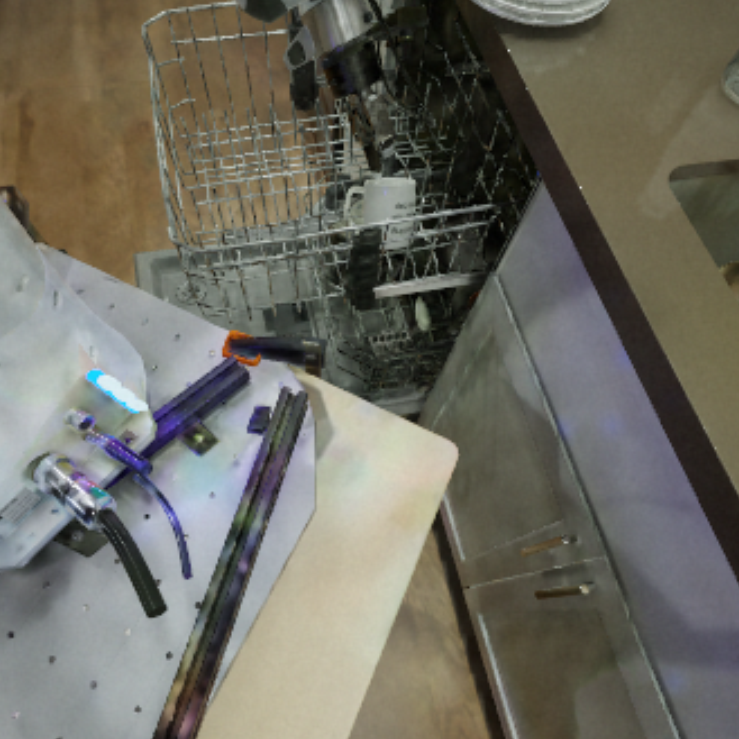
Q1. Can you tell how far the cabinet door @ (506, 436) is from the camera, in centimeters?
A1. 76.6 cm

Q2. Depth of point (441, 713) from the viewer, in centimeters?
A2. 100.8 cm

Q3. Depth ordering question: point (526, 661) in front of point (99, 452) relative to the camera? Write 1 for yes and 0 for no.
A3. 0

